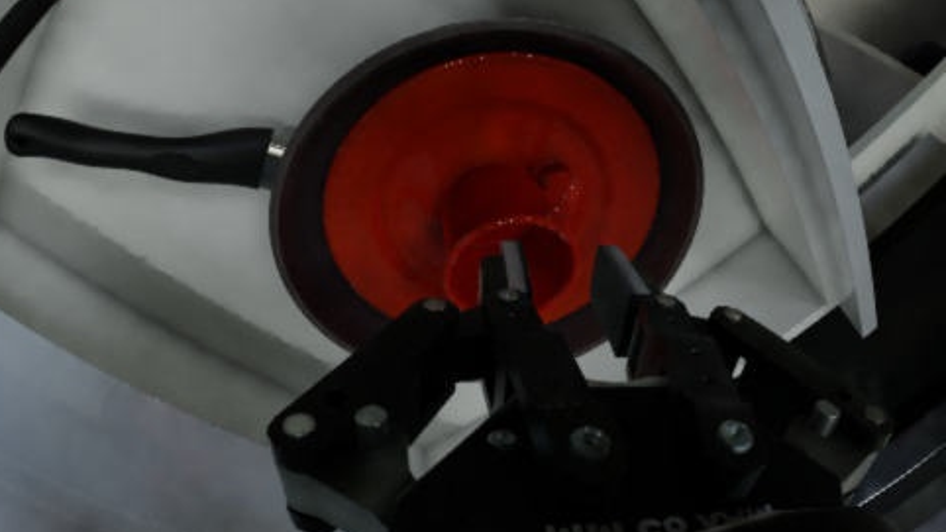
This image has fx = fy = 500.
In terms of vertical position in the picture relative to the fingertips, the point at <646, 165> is further up.
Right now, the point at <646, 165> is 22.3 centimetres from the gripper tips.
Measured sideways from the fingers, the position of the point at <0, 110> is 36.7 centimetres to the left.
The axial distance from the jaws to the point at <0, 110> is 10.8 centimetres.
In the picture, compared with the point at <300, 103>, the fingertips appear lower.
